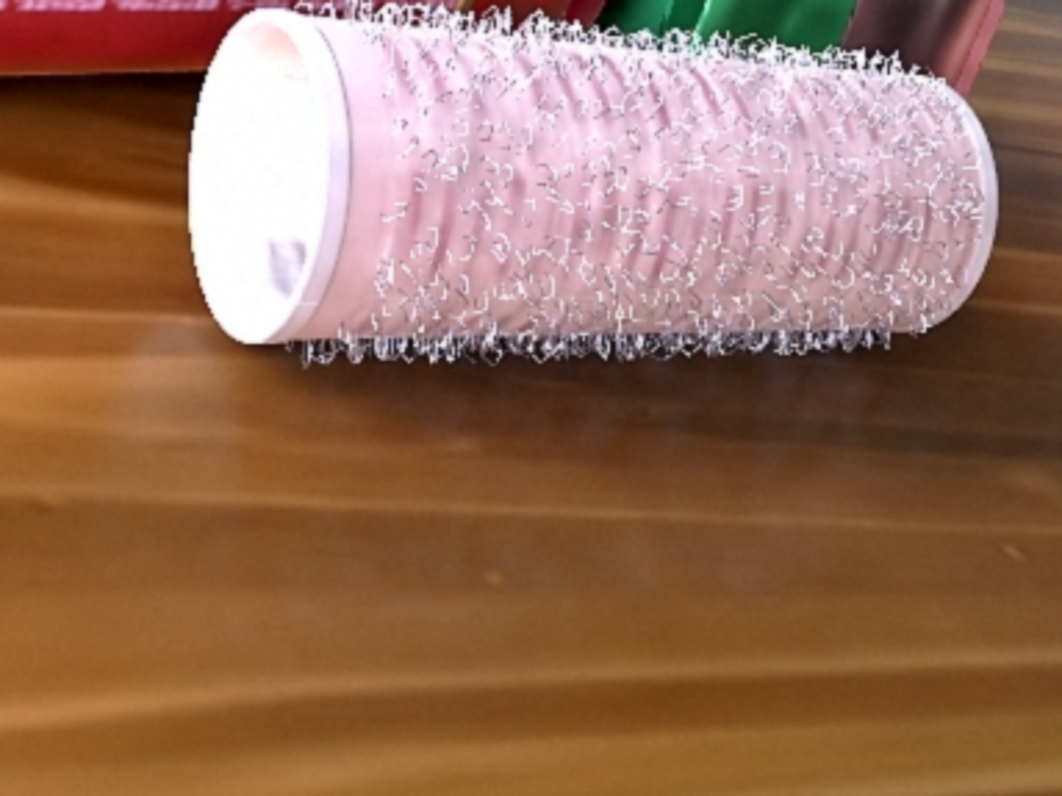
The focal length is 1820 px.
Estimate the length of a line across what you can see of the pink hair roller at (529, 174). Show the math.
Real size ≈ 7.5 cm
Edge pixels: (188, 180), (994, 168)
Size in pixels = sqrt((994 - 188)^2 + (180 - 168)^2) = 806 px
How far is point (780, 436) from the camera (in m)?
0.169
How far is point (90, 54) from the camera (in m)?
0.170
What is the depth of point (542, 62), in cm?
15.1
